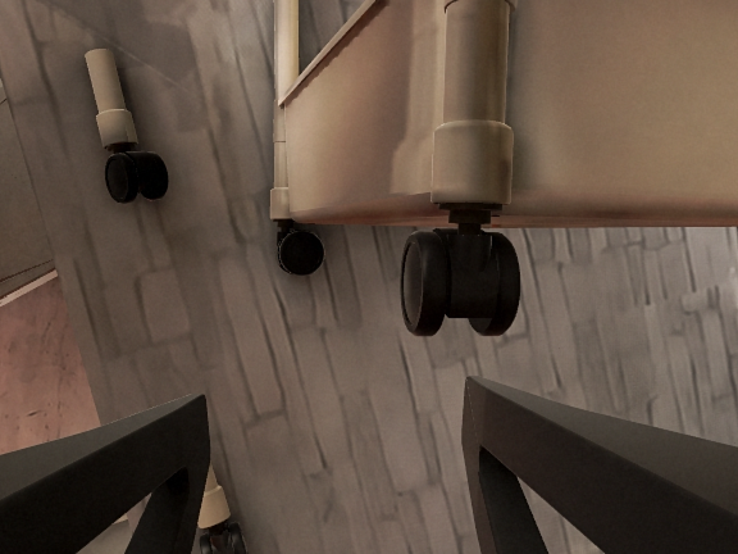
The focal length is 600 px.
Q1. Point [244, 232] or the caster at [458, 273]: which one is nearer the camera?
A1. caster at [458, 273]

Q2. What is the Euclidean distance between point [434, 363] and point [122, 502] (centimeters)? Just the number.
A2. 37.8

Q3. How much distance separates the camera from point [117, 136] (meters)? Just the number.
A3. 0.347

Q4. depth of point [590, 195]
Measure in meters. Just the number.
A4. 0.171

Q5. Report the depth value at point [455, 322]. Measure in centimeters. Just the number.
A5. 44.4

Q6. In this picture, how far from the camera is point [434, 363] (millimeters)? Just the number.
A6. 440

